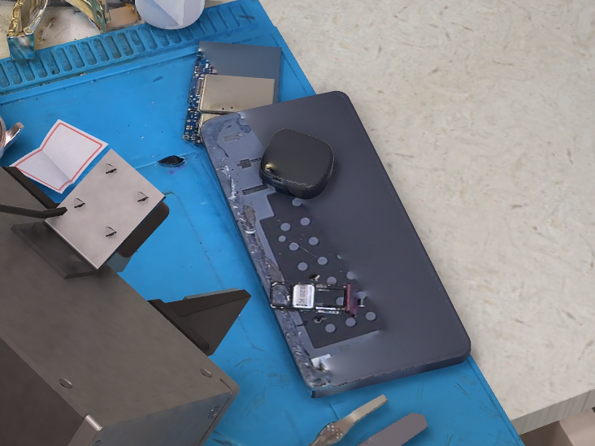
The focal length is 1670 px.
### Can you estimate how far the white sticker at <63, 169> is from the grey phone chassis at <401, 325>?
My estimate is 175 millimeters.

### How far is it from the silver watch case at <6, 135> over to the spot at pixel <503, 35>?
Straight line: 262 millimeters.

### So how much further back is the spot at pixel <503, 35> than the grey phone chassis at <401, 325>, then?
Something like 129 millimeters.

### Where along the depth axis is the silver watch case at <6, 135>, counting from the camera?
777 millimeters or so.

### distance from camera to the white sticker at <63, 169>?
The white sticker at <63, 169> sits about 777 millimeters away.

